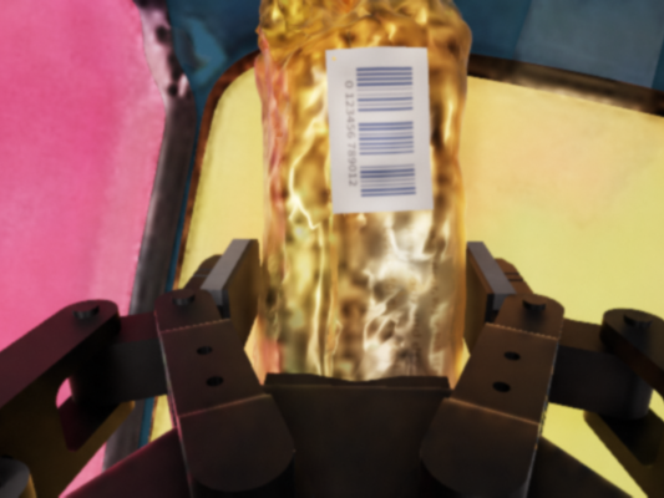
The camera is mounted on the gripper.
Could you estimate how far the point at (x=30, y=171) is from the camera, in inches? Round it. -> around 8 in
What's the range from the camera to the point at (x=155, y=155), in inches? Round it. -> around 8 in
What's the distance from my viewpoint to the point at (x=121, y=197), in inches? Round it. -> around 8 in
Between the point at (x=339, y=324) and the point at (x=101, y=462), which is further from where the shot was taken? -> the point at (x=101, y=462)
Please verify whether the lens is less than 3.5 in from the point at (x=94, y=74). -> nope
